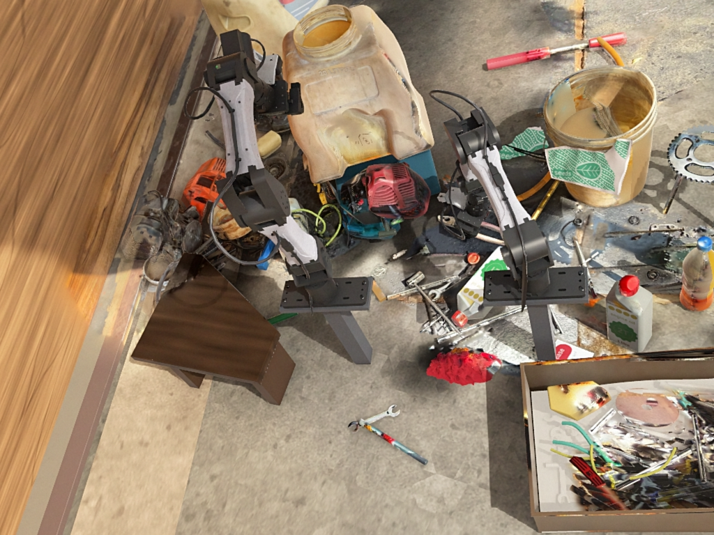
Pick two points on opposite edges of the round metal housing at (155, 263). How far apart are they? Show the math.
Real size ≈ 9.1 cm
Opposite edges: (147, 279), (162, 253)
Apparent size = √((162 - 147)² + (279 - 253)²) = 30 px
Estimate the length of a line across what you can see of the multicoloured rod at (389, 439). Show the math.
Real size ≈ 19.9 cm
Opposite edges: (359, 420), (427, 463)
Apparent size = √((427 - 359)² + (463 - 420)²) = 80 px
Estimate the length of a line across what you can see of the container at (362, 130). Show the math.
Real size ≈ 63.5 cm
Opposite edges: (321, 7), (396, 233)
Apparent size = √((396 - 321)² + (233 - 7)²) = 238 px
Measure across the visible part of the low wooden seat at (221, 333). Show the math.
Real size ≈ 40.8 cm
Opposite edges: (158, 302), (293, 369)
Apparent size = √((293 - 158)² + (369 - 302)²) = 151 px
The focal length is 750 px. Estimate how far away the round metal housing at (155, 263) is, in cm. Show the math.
Depth = focal length × real size / apparent size = 750 × 9.1 / 30 = 227.5 cm
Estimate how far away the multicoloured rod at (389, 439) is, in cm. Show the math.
Depth = focal length × real size / apparent size = 750 × 19.9 / 80 = 186.6 cm
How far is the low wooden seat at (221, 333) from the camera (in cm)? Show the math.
Depth = focal length × real size / apparent size = 750 × 40.8 / 151 = 202.6 cm
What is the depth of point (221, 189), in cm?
129.5
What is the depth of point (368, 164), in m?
2.234
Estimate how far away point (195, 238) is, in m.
2.251
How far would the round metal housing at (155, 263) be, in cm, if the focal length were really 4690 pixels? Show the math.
Depth = focal length × real size / apparent size = 4690 × 9.1 / 30 = 1422.6 cm
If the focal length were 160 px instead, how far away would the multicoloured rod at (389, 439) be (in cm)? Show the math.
Depth = focal length × real size / apparent size = 160 × 19.9 / 80 = 39.8 cm
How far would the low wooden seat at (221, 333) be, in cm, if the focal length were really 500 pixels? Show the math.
Depth = focal length × real size / apparent size = 500 × 40.8 / 151 = 135.1 cm
